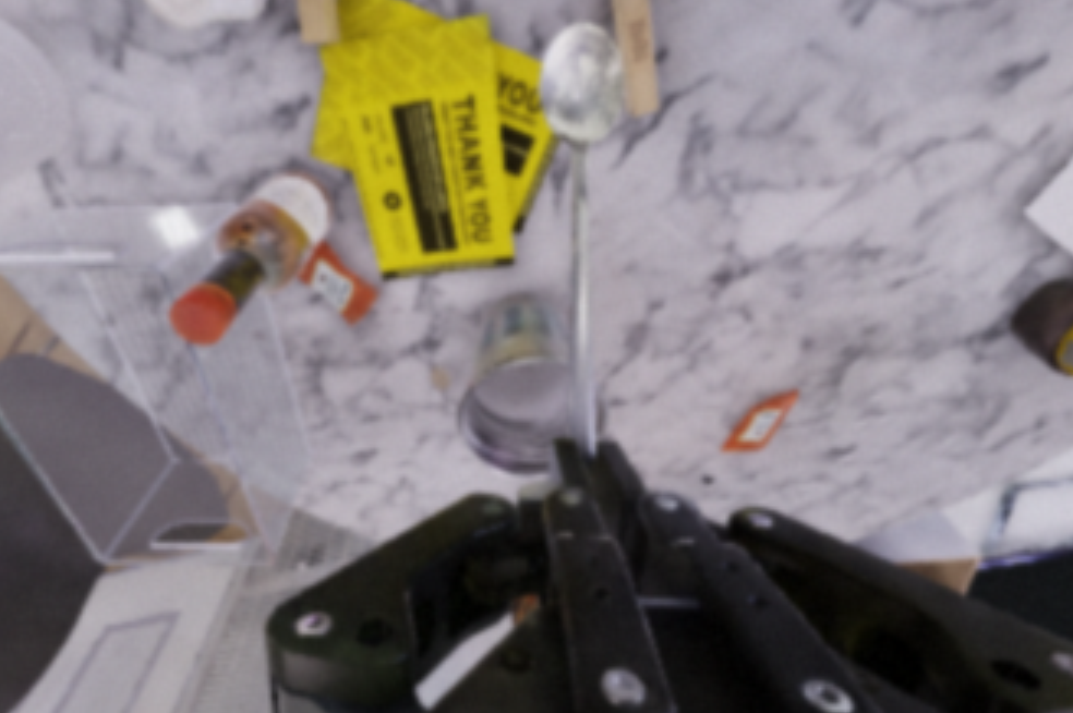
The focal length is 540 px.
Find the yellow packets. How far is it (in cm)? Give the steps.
Pixel: (433, 125)
Edge pixels: (353, 168), (500, 139)
Apparent size = √((500 - 353)² + (168 - 139)²) = 150 px
Real size ≈ 10.1 cm
Distance from the camera = focal length × real size / apparent size = 540 × 10.1 / 150 = 36.4 cm
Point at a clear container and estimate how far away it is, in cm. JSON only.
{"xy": [204, 456], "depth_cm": 53.7}
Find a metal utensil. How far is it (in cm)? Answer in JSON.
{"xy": [570, 116], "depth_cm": 19.5}
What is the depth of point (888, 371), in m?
0.45
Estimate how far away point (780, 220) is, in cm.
38.4
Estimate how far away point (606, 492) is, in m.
0.15
